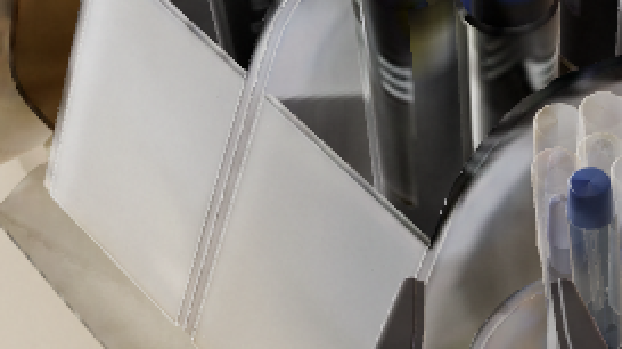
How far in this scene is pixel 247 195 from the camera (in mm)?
325

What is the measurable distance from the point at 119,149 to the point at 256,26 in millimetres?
40

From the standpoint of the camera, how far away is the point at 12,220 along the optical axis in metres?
0.526

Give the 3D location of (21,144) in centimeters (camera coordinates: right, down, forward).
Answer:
(-9.8, -1.0, 60.3)

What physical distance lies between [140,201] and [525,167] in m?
0.092

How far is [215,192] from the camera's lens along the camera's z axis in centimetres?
33.2

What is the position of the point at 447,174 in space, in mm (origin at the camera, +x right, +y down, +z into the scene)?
(24, 0, 312)

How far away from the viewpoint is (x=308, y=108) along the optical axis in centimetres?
32.7

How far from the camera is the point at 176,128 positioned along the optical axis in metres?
0.336

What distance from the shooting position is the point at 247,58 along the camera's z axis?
1.128 ft

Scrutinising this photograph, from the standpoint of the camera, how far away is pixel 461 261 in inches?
11.74

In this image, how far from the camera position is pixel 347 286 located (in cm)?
31.0

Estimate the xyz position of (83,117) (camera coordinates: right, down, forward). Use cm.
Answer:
(-4.6, -1.1, 35.8)

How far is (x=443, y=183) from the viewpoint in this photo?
12.35 inches
